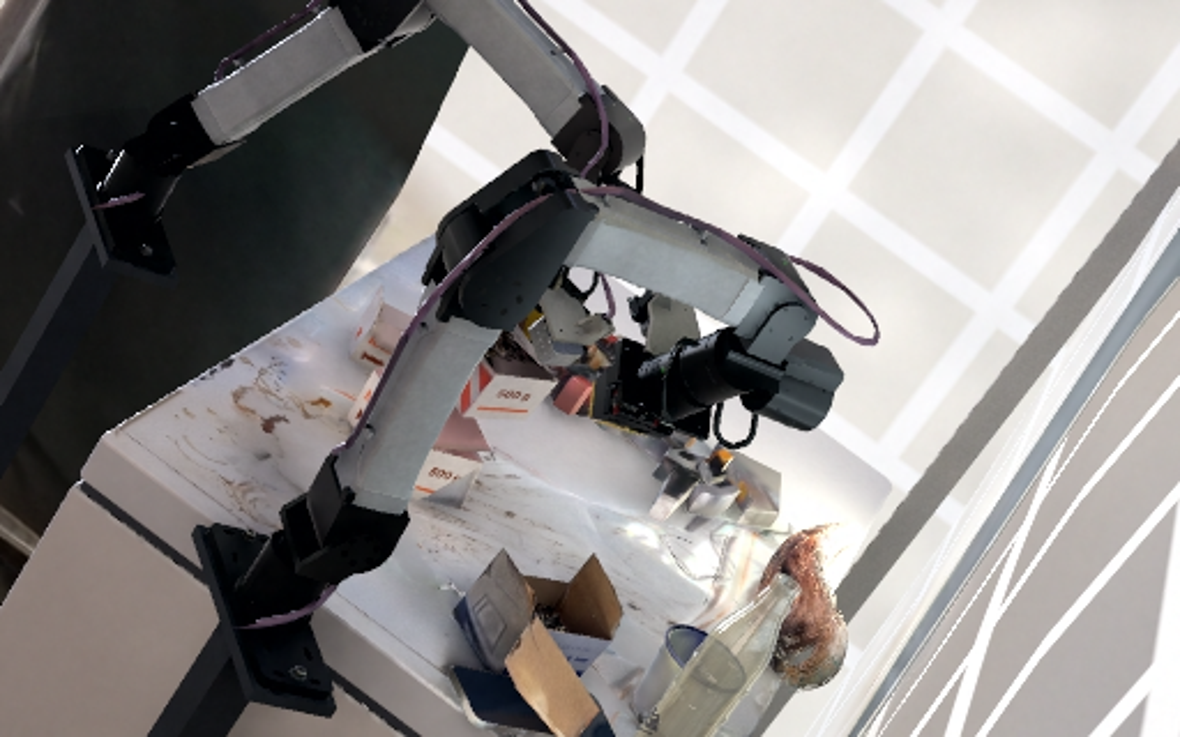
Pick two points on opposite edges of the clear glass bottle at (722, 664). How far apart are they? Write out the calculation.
True size ≈ 5.8 cm
Opposite edges: (698, 646), (753, 686)
Size in the image = √((753 − 698)² + (686 − 646)²) = 68 px
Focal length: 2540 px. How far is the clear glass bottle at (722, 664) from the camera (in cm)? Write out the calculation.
Depth = focal length × true size / size in the image = 2540 × 5.8 / 68 = 216.6 cm
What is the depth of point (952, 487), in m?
3.203
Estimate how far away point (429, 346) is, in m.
1.998
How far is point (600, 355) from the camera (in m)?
2.954
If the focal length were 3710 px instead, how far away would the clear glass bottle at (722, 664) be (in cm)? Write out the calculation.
Depth = focal length × true size / size in the image = 3710 × 5.8 / 68 = 316.4 cm
